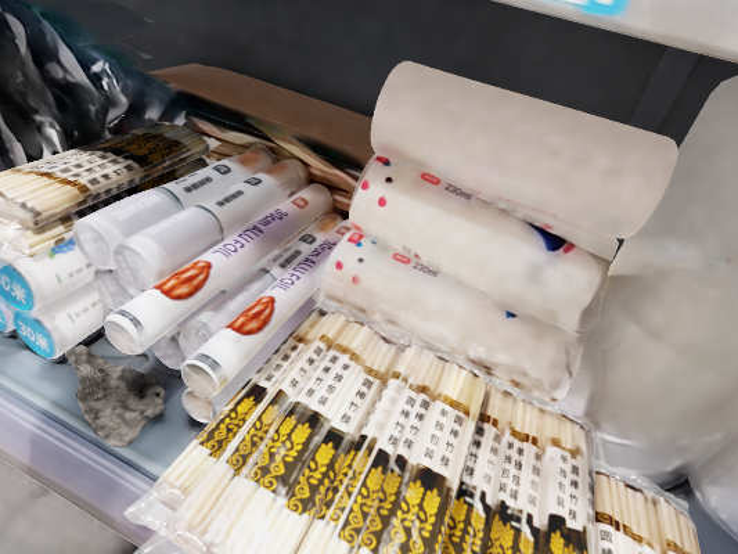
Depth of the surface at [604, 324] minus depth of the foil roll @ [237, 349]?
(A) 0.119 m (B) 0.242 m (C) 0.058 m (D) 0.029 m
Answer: C
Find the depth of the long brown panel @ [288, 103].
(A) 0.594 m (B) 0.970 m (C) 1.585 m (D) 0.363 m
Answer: A
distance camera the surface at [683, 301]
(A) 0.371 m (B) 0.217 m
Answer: A
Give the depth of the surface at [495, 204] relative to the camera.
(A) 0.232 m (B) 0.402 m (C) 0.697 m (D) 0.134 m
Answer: B
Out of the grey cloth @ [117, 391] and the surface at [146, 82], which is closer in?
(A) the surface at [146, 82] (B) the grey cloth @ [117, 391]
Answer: B
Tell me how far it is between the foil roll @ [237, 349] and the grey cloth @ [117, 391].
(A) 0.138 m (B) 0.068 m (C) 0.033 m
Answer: A
